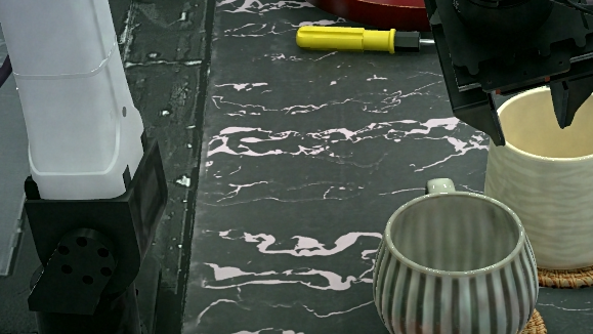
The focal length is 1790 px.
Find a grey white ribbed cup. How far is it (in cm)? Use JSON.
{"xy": [482, 252], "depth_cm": 116.1}
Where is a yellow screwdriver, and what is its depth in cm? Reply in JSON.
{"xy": [323, 40], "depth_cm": 144.9}
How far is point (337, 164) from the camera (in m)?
1.32
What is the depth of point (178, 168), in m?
1.33
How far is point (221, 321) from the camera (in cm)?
117.5
